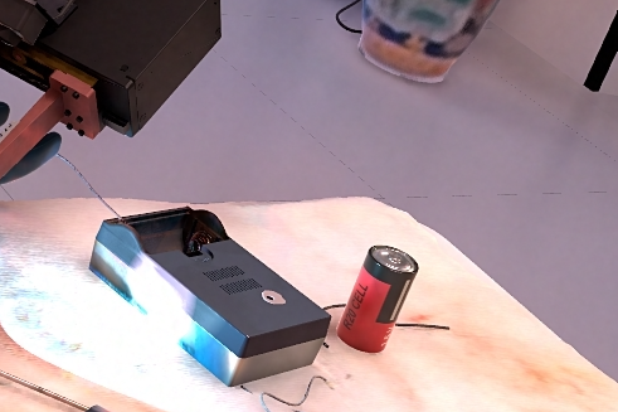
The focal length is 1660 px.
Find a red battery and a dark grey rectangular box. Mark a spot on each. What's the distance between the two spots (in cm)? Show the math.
Red battery: pixel (369, 314), depth ≈ 98.2 cm
Dark grey rectangular box: pixel (217, 318), depth ≈ 91.5 cm
Difference in the image plane ≈ 9.3 cm
Depth difference = 98.2 − 91.5 = 6.7 cm
Distance = √(difference in the image plane² + depth difference²) = √(9.3² + 6.7²) = 11.5 cm
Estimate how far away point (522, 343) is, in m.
1.065
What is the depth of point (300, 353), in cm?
94.6
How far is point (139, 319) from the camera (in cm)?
95.3
